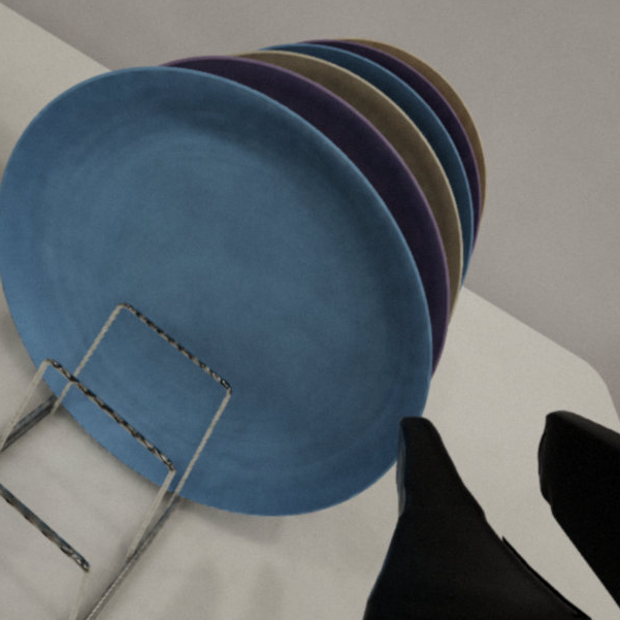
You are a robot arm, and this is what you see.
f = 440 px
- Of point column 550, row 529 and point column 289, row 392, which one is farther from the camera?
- Point column 550, row 529.
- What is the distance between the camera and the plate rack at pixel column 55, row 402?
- About 23.9 centimeters.
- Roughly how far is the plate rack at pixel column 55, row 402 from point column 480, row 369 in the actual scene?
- About 38.7 centimeters.
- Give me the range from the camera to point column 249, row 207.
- About 18.0 centimeters.
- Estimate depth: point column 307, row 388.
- About 20.9 centimeters.
